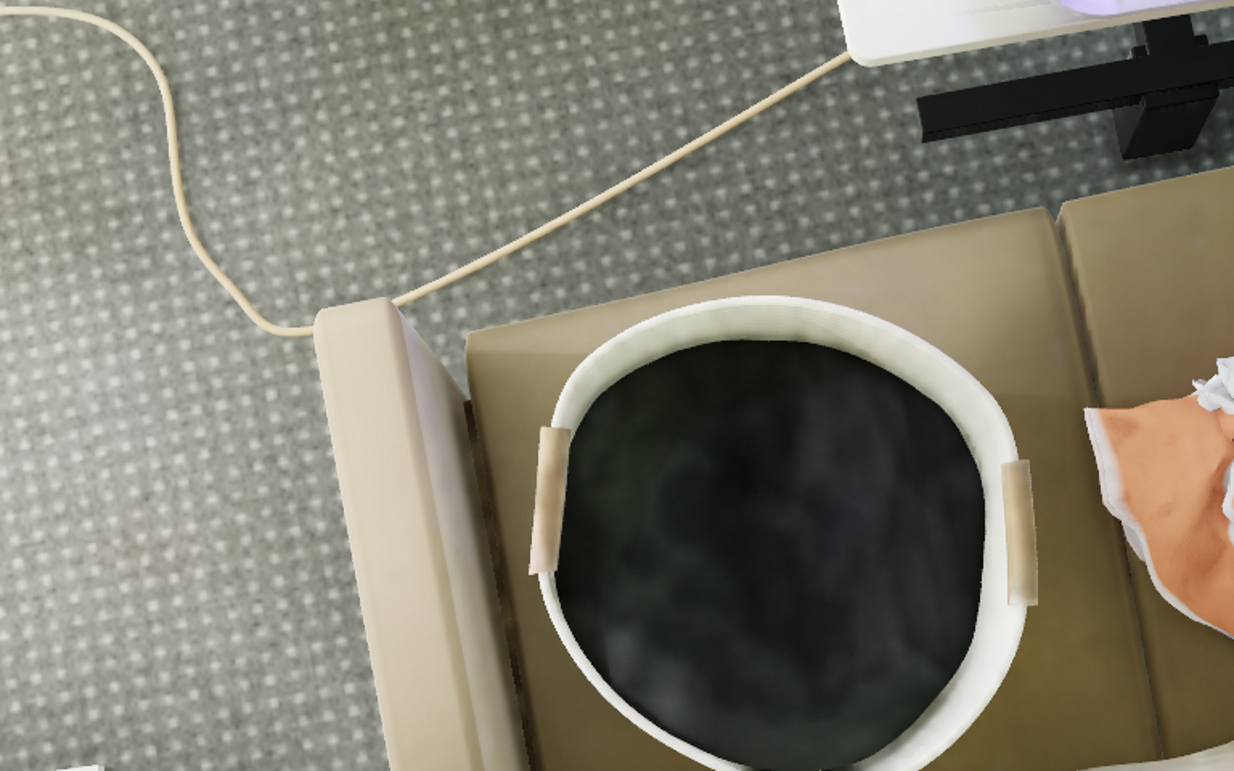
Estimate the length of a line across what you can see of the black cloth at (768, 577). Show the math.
Actual size ≈ 36.8 cm
Opposite edges: (746, 766), (796, 340)
Size in pixels = √((796 - 746)² + (766 - 340)²) = 429 px
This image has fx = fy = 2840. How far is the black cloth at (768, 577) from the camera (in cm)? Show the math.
Distance = focal length × actual size / size in pixels = 2840 × 36.8 / 429 = 243.6 cm
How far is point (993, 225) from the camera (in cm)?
271.7
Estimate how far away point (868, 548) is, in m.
2.38
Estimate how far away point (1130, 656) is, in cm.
266.1
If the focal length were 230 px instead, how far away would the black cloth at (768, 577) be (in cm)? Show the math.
Distance = focal length × actual size / size in pixels = 230 × 36.8 / 429 = 19.7 cm
